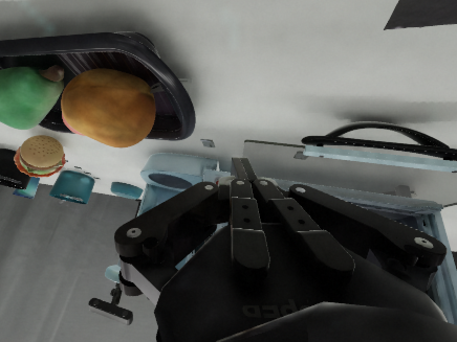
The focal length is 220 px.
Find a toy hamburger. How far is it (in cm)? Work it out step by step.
Pixel: (33, 162)
Opposite edges: (31, 137), (48, 176)
Size in the image = sqrt((48 - 31)^2 + (176 - 137)^2) = 43 px
Real size: about 8.2 cm
Distance from the camera = focal length * real size / size in the image = 220 * 8.2 / 43 = 42.0 cm
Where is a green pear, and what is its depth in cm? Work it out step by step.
Pixel: (1, 94)
Opposite edges: (17, 66), (20, 129)
Size in the image = sqrt((20 - 17)^2 + (129 - 66)^2) = 63 px
Real size: about 6.7 cm
Distance from the camera = focal length * real size / size in the image = 220 * 6.7 / 63 = 23.4 cm
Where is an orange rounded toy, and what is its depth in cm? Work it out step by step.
Pixel: (126, 116)
Opposite edges: (98, 140), (119, 71)
Size in the image = sqrt((119 - 98)^2 + (140 - 71)^2) = 72 px
Real size: about 6.6 cm
Distance from the camera = focal length * real size / size in the image = 220 * 6.6 / 72 = 20.2 cm
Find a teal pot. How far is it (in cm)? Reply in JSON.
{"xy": [84, 185], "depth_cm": 68.8}
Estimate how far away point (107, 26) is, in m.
0.181
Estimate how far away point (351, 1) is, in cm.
13.1
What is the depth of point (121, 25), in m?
0.177
